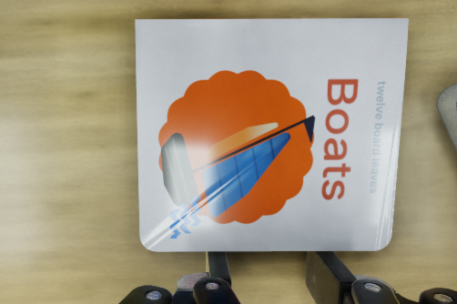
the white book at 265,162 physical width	10.0 centimetres
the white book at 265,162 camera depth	14.2 centimetres
